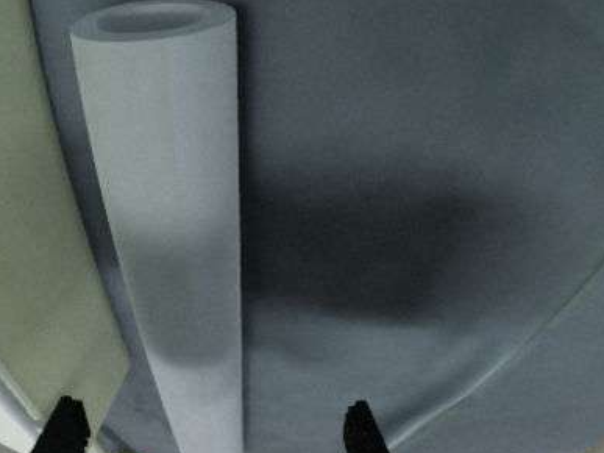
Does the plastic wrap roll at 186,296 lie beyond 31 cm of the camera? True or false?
false

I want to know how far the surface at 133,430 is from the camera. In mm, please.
~336 mm

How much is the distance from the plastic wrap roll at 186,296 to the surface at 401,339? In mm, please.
~100 mm

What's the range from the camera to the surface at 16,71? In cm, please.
~11.1 cm

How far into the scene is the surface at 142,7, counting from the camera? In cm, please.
~9.9 cm

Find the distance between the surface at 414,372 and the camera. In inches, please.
~7.9 in

